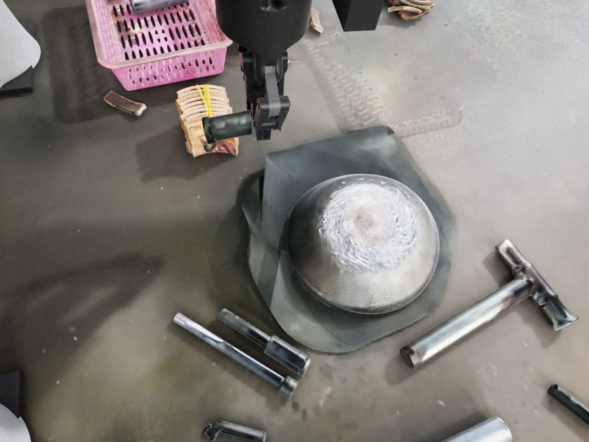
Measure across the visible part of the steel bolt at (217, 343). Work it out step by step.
Physical span ≈ 15.8 cm
Edges: (174, 316), (293, 390)
Apparent span = sqrt((293 - 174)^2 + (390 - 316)^2) = 140 px
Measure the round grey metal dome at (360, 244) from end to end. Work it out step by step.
Physical span ≈ 19.3 cm
Edges: (286, 244), (439, 244)
Apparent span = 439 - 286 = 153 px
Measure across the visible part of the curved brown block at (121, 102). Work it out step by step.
Physical span ≈ 6.5 cm
Edges: (105, 95), (143, 111)
Apparent span = sqrt((143 - 105)^2 + (111 - 95)^2) = 41 px
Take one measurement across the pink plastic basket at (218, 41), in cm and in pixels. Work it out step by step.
Physical span ≈ 19.8 cm
Edges: (94, 45), (229, 45)
Apparent span = 229 - 94 = 135 px
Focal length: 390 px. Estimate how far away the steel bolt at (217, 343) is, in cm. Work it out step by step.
Depth = focal length * physical span / apparent span = 390 * 15.8 / 140 = 44.0 cm
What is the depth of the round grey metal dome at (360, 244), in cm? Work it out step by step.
Depth = focal length * physical span / apparent span = 390 * 19.3 / 153 = 49.2 cm
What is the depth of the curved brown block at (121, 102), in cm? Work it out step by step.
Depth = focal length * physical span / apparent span = 390 * 6.5 / 41 = 61.8 cm
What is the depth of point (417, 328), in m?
0.48
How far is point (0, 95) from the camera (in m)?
0.61
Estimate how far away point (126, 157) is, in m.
0.57
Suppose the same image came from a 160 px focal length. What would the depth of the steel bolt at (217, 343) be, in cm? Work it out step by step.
Depth = focal length * physical span / apparent span = 160 * 15.8 / 140 = 18.1 cm
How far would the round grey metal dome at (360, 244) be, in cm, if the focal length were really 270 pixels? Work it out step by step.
Depth = focal length * physical span / apparent span = 270 * 19.3 / 153 = 34.1 cm
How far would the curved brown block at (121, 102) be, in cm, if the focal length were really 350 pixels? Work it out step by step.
Depth = focal length * physical span / apparent span = 350 * 6.5 / 41 = 55.5 cm
